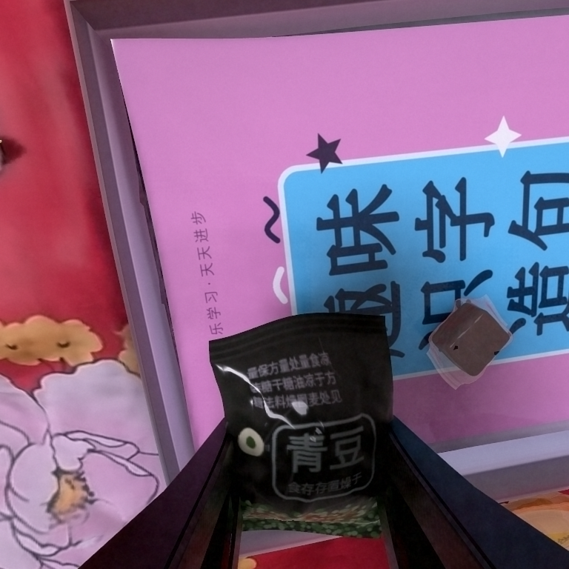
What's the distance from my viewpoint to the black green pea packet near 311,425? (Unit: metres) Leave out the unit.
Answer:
0.083
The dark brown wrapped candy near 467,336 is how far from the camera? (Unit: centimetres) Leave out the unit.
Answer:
16.1
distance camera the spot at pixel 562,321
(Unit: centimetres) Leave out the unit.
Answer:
18.7
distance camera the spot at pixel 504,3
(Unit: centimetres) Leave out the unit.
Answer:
15.1
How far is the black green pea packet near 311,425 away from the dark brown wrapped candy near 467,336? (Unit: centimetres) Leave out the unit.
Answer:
11.1
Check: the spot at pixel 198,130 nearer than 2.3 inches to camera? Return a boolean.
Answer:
false
